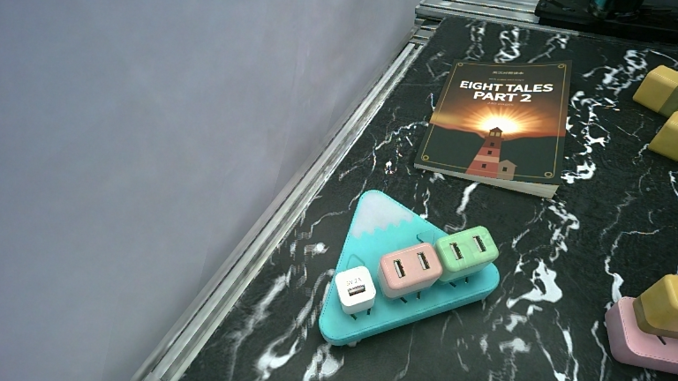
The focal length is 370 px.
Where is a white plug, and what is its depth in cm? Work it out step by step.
Pixel: (355, 281)
Opposite edges: (339, 295), (373, 284)
Size in the image = √((373 - 339)² + (295 - 284)²) = 36 px
Actual size ≈ 2.6 cm
Distance = focal length · actual size / size in the image = 370 · 2.6 / 36 = 26.7 cm
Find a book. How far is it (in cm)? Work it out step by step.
Pixel: (517, 107)
Opposite edges: (437, 101), (565, 130)
Size in the image = √((565 - 437)² + (130 - 101)²) = 131 px
Actual size ≈ 14.8 cm
Distance = focal length · actual size / size in the image = 370 · 14.8 / 131 = 41.8 cm
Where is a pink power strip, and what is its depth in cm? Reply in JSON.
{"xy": [651, 350], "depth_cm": 26.0}
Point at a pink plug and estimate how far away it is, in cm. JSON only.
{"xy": [415, 270], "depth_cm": 26.0}
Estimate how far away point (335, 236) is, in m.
0.376
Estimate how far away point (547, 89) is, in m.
0.449
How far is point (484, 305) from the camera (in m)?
0.319
